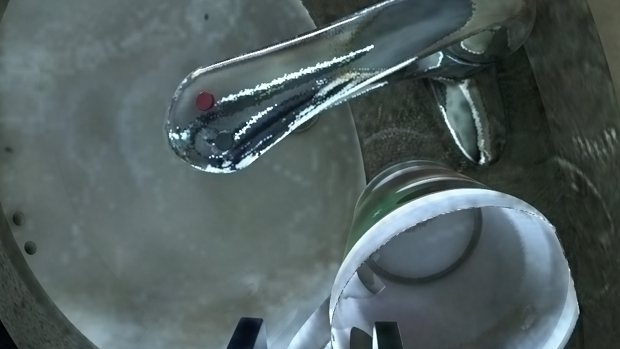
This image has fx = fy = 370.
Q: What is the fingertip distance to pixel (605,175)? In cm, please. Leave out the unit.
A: 15
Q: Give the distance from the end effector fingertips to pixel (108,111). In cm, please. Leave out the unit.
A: 34
